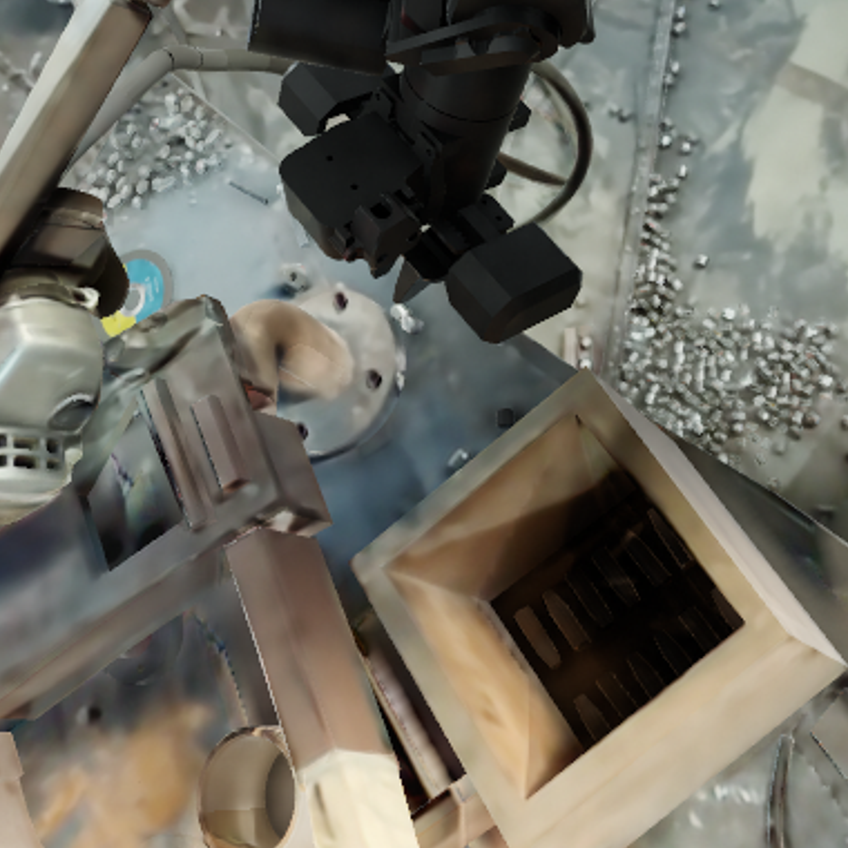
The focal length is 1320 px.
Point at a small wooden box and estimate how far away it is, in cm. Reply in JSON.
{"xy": [454, 630], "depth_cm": 61.4}
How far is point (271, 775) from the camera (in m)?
0.74
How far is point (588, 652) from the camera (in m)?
0.66
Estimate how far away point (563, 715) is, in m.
0.66
